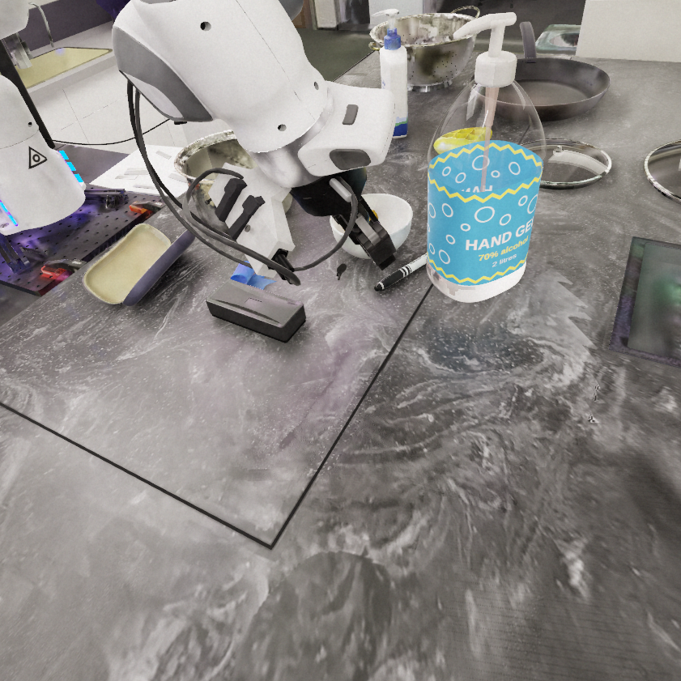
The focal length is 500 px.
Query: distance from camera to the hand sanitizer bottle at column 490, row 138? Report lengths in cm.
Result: 47.3 centimeters.
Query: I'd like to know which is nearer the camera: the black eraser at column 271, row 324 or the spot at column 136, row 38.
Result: The spot at column 136, row 38.
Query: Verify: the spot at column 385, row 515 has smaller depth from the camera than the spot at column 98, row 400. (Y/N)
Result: Y.
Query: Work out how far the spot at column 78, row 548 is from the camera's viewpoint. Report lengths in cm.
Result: 45.8 centimeters.
